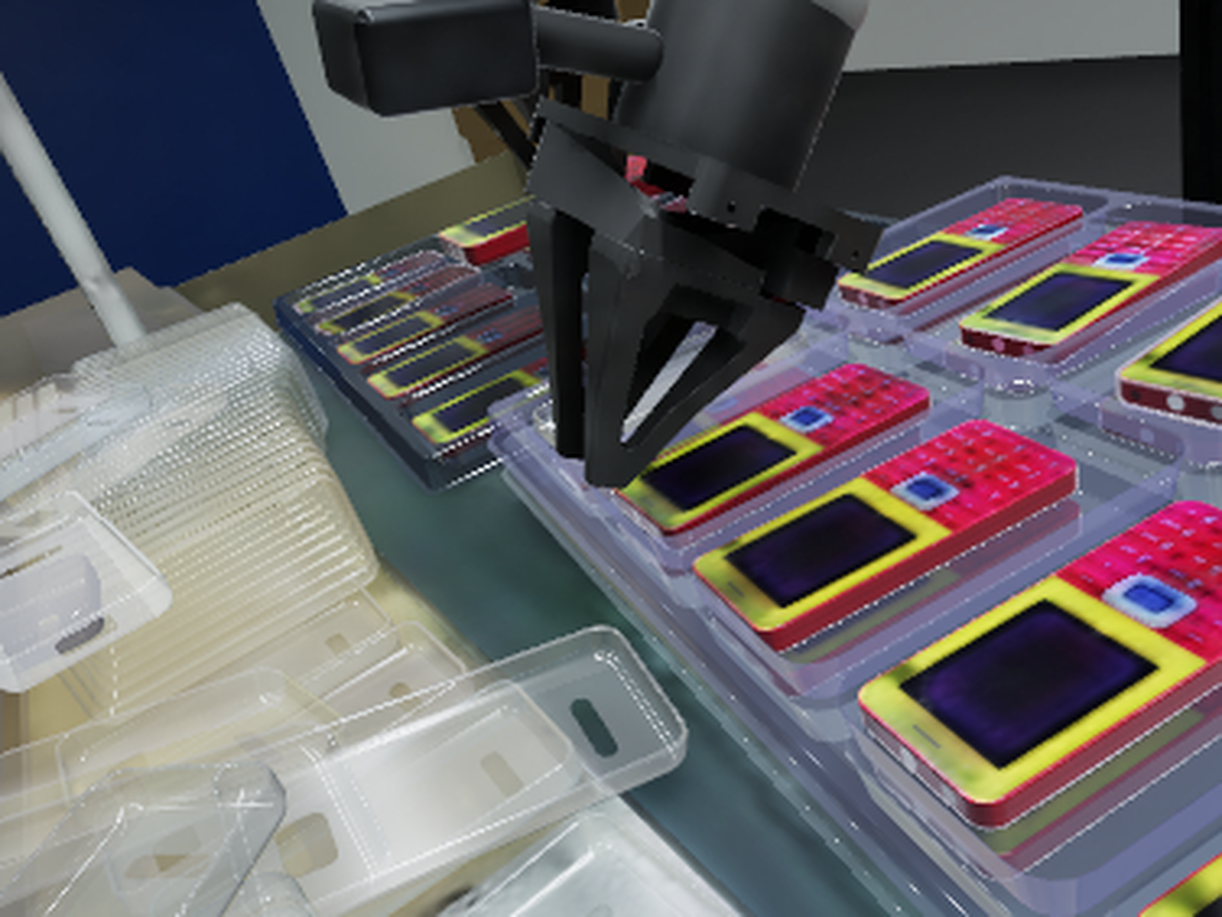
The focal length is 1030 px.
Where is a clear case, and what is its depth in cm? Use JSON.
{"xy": [411, 788], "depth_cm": 29.2}
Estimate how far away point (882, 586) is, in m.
0.309
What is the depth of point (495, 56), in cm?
23.5
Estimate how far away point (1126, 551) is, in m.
0.285
